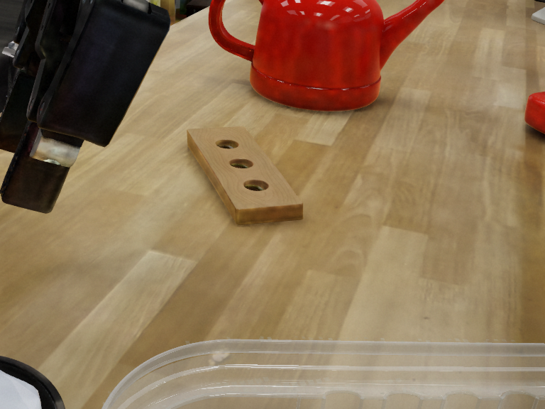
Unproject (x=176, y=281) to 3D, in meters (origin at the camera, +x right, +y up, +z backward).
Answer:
(-0.046, -0.037, -0.370)

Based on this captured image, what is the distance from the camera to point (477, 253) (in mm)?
420

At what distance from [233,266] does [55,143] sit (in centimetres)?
12.4

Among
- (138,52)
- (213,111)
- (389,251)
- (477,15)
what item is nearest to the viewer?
(138,52)

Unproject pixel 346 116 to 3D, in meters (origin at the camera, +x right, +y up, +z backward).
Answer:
(0.058, 0.069, -0.599)

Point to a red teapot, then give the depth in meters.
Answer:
[313,48], 0.582 meters

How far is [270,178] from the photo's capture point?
45.9cm

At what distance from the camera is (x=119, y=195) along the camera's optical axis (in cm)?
44.5

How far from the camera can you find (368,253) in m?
0.41

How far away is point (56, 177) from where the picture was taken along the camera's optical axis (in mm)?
315

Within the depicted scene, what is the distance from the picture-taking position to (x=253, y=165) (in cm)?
47.3

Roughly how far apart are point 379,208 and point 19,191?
0.22 meters

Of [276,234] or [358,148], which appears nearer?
[276,234]

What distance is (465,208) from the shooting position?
18.48 inches

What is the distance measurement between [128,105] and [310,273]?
0.485 ft

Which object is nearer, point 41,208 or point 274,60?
point 41,208

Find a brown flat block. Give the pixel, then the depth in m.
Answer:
(260, 186), 0.457 m

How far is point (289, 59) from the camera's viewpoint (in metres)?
0.59

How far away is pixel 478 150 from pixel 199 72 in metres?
0.25
